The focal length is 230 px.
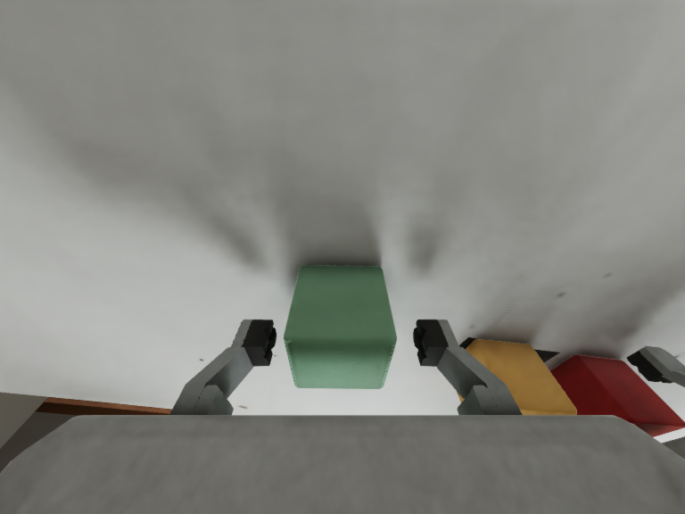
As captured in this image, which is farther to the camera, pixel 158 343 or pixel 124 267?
pixel 158 343

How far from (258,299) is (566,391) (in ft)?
0.834

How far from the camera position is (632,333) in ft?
0.559

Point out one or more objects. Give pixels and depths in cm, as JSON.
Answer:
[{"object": "green block", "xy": [326, 332], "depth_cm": 9.5}]

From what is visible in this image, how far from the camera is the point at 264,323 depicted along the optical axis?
0.378ft

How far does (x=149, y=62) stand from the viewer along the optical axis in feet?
0.252

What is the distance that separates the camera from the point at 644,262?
0.129 meters

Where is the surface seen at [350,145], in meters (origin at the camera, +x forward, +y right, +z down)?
(0.092, 0.003, -0.045)

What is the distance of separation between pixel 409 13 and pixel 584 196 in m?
0.108

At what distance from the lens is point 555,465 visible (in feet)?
0.214

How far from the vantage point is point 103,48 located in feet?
0.245

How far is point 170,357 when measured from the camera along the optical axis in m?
0.193

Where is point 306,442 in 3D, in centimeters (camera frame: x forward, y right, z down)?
(6.9, -1.1, 5.6)

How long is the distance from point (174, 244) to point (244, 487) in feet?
0.365

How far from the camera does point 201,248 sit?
12.4 centimetres

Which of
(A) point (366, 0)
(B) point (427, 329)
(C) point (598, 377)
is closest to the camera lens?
(A) point (366, 0)

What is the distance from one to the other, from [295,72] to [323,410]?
0.988ft

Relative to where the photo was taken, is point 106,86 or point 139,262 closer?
point 106,86
